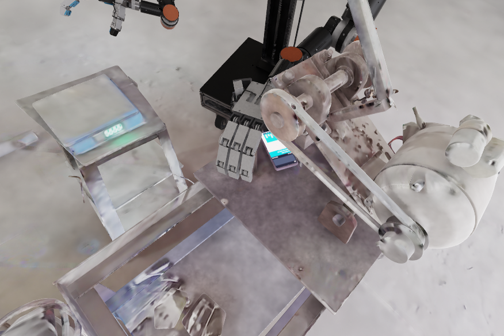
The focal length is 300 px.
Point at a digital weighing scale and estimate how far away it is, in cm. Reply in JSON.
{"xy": [94, 109], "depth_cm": 96.0}
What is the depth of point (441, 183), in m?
0.515
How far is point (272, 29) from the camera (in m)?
1.654
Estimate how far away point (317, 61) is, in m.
0.731
